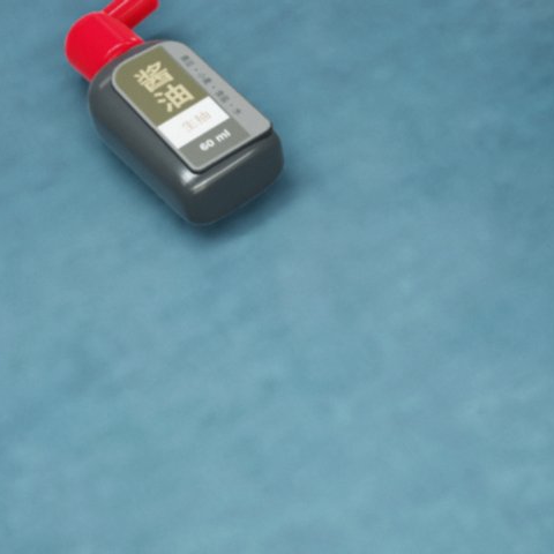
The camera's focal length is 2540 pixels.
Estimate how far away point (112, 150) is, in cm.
100.4
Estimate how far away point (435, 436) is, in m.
0.897
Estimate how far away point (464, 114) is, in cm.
99.0
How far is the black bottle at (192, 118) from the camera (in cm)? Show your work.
Physical size ≈ 5.0 cm
Edge pixels: (138, 176), (228, 82)
Size in pixels = √((228 − 138)² + (176 − 82)²) = 130 px
Depth = focal length × physical size ÷ size in pixels = 2540 × 5.0 ÷ 130 = 97.7 cm
